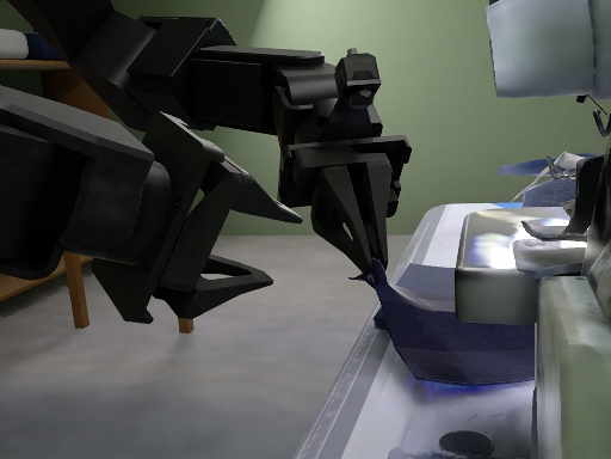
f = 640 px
1. Compute the depth of the spot at pixel 534,166 in camera coordinates.
A. 72 centimetres
B. 271 centimetres
C. 140 centimetres
A.
2. Compute the depth of the spot at pixel 439,349 in camera coordinates.
A. 19 centimetres
B. 28 centimetres
C. 41 centimetres
D. 61 centimetres
C.
3. Compute the depth of the spot at pixel 196,264 in camera coordinates.
A. 71 centimetres
B. 147 centimetres
C. 34 centimetres
C.
4. Compute the depth of the spot at pixel 186,145 in camera coordinates.
A. 20 centimetres
B. 33 centimetres
B.
5. Compute the depth of the spot at pixel 61,148 in camera coordinates.
A. 29 centimetres
B. 8 centimetres
C. 12 centimetres
D. 19 centimetres
A.
6. Compute the depth of the spot at pixel 180,32 in camera coordinates.
A. 70 centimetres
B. 126 centimetres
C. 225 centimetres
D. 39 centimetres
A.
7. Let me know the depth of the spot at pixel 152,20.
A. 74 centimetres
B. 158 centimetres
A.
